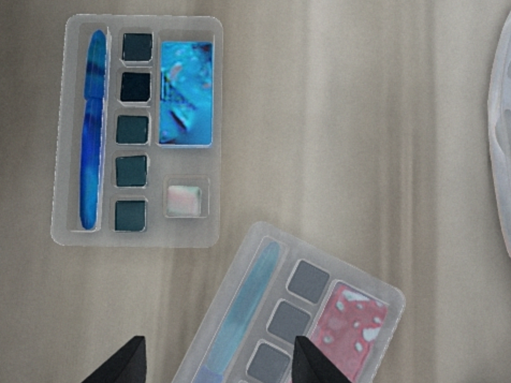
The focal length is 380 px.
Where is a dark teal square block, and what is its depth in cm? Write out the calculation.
Location: (128, 172)
Edge pixels: (115, 171), (147, 171)
Apparent size = 147 − 115 = 32 px
Actual size ≈ 2.0 cm
Distance = focal length × actual size ÷ apparent size = 380 × 2.0 ÷ 32 = 23.8 cm
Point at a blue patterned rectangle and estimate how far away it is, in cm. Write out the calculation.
Location: (193, 86)
Edge pixels: (185, 144), (187, 42)
Apparent size = √((187 − 185)² + (144 − 42)²) = 102 px
Actual size ≈ 7.0 cm
Distance = focal length × actual size ÷ apparent size = 380 × 7.0 ÷ 102 = 26.1 cm
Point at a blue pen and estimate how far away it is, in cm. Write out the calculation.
Location: (90, 190)
Edge pixels: (85, 229), (97, 30)
Apparent size = √((97 − 85)² + (229 − 30)²) = 199 px
Actual size ≈ 12.9 cm
Distance = focal length × actual size ÷ apparent size = 380 × 12.9 ÷ 199 = 24.6 cm
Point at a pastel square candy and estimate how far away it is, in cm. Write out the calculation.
Location: (177, 205)
Edge pixels: (167, 200), (200, 202)
Apparent size = √((200 − 167)² + (202 − 200)²) = 33 px
Actual size ≈ 2.1 cm
Distance = focal length × actual size ÷ apparent size = 380 × 2.1 ÷ 33 = 24.2 cm
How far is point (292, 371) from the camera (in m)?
0.106
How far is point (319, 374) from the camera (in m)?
0.080
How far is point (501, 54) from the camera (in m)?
0.252
